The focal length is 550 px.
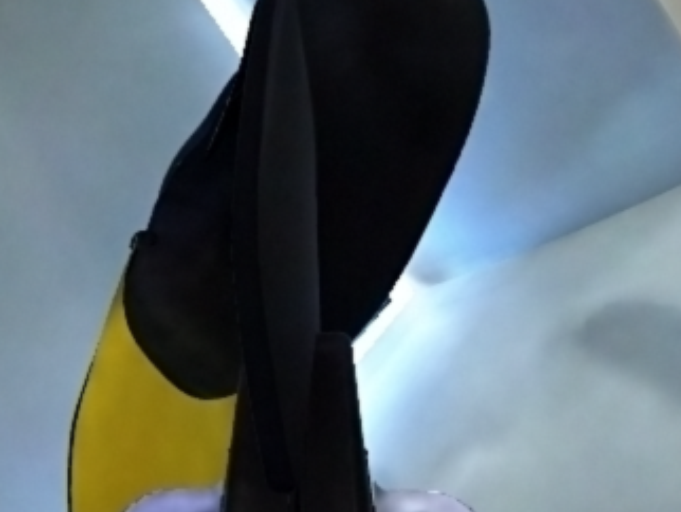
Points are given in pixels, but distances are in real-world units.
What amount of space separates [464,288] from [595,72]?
27.0 centimetres

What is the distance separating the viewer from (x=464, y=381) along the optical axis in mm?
420

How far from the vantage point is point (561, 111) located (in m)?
0.46

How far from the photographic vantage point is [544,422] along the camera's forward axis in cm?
31.1

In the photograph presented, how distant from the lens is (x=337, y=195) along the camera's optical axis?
11.0cm

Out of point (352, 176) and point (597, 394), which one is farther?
point (597, 394)

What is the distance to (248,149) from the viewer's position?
2.46 inches

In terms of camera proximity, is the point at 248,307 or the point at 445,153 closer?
the point at 248,307

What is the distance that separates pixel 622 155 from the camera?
44.6 centimetres

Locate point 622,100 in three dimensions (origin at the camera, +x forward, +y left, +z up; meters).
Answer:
(0.418, -0.248, 0.125)

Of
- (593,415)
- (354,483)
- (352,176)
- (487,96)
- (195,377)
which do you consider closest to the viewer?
(354,483)

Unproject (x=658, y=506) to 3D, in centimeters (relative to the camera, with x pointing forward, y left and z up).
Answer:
(20.0, -14.0, -11.6)

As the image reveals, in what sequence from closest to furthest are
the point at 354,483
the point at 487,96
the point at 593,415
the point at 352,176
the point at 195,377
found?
the point at 354,483 → the point at 352,176 → the point at 195,377 → the point at 593,415 → the point at 487,96

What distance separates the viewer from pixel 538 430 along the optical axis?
0.31 metres

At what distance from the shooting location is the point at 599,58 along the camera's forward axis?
0.41 metres

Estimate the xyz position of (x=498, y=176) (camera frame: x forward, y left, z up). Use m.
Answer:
(0.534, -0.160, 0.076)

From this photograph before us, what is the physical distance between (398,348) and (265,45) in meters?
0.51

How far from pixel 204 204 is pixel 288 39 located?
0.16 m

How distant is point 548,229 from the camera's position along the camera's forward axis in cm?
53.3

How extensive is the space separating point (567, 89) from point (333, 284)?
1.352 ft

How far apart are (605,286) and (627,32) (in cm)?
20.7

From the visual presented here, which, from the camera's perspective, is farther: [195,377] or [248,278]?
[195,377]

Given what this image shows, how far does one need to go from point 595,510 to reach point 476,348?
23.5cm
